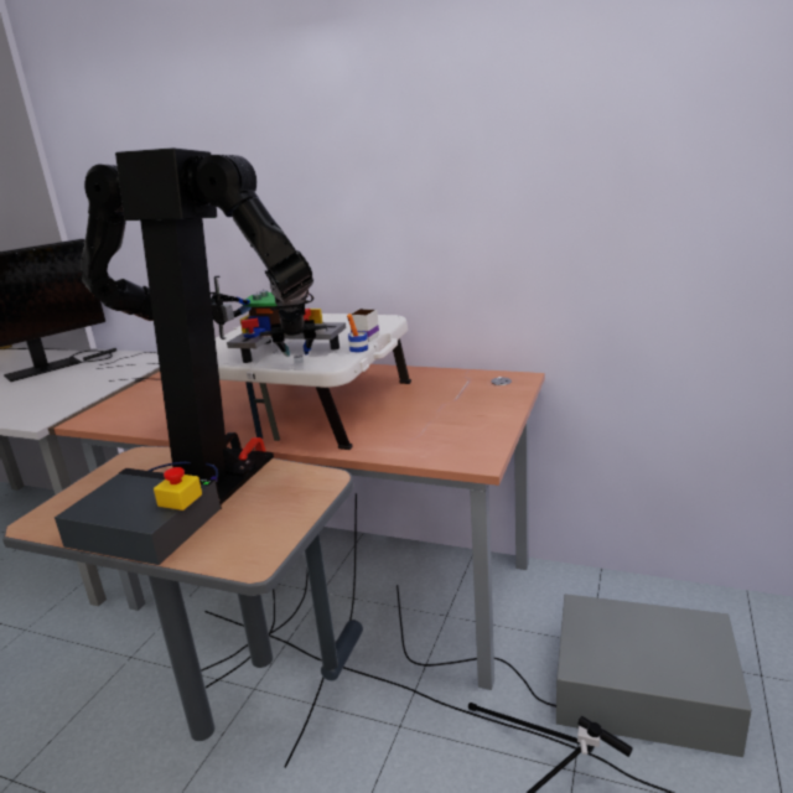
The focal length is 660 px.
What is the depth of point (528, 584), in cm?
228.0
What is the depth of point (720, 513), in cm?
209.9
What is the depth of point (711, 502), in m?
2.095
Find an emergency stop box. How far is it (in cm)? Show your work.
Location: (181, 497)
Opposite edges: (167, 507), (188, 475)
Span in the image = sqrt((188 - 167)^2 + (507 - 475)^2) = 38 px
True span ≈ 7.5 cm
Distance = focal length * true span / span in the image = 660 * 7.5 / 38 = 130.3 cm
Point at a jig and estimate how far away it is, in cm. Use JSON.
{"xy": [247, 343], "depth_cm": 171.1}
